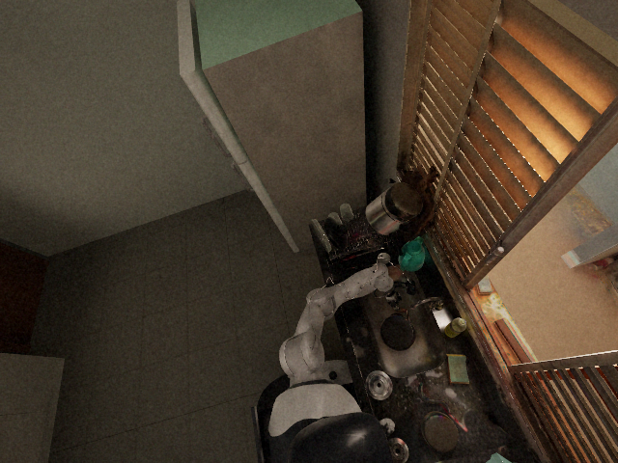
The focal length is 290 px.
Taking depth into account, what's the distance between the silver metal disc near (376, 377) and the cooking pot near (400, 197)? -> 79 cm
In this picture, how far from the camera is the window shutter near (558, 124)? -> 54 cm
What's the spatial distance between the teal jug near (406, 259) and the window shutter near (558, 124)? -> 86 cm
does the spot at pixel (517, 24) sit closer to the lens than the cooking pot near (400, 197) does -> yep
